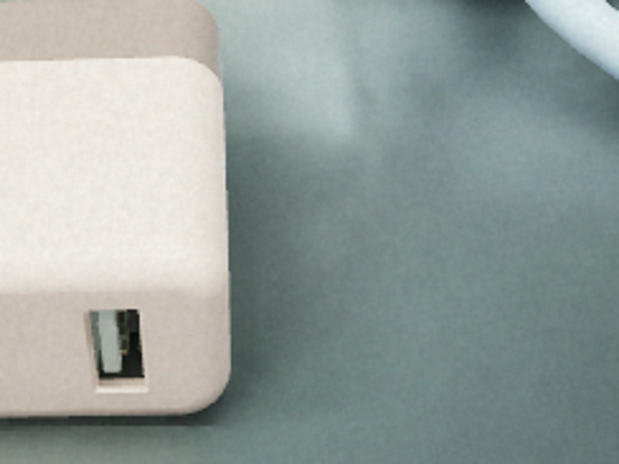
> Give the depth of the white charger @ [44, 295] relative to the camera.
5.2 inches
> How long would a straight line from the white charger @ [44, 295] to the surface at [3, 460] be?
1.0 inches
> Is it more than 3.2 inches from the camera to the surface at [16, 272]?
yes
